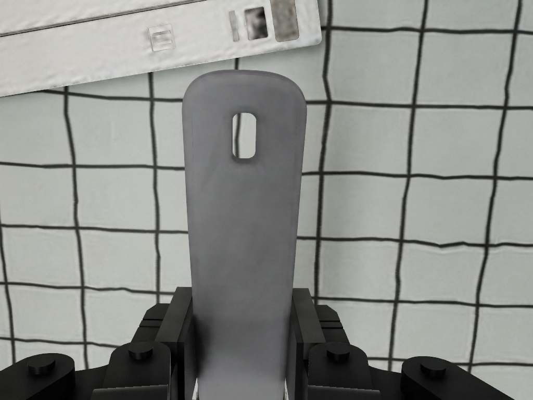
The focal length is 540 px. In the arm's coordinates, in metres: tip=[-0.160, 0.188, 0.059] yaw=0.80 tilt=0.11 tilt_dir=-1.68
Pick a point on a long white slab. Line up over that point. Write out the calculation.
Long white slab: at (18, 66)
Spot straight below the gripper: (271, 189)
Offset right in the image ≈ -0.129 m
Offset up in the image ≈ 0.063 m
Image right, in the arm's axes = (cos(yaw), sin(yaw)) = (cos(0.80), sin(0.80)) = (0.697, 0.717)
Image up, in the arm's axes = (-sin(yaw), cos(yaw)) = (-0.717, 0.697)
Move = offset right · image right + offset up · image up = -0.129 · (0.697, 0.717) + 0.063 · (-0.717, 0.697) = (-0.135, -0.049) m
Target = tip + move = (-0.160, 0.188) + (-0.135, -0.049) = (-0.295, 0.139) m
Distance to move = √((-0.135)² + (-0.049)²) = 0.144 m
Lined up to begin with (within 0.02 m)? 0.144 ≥ 0.02, so no
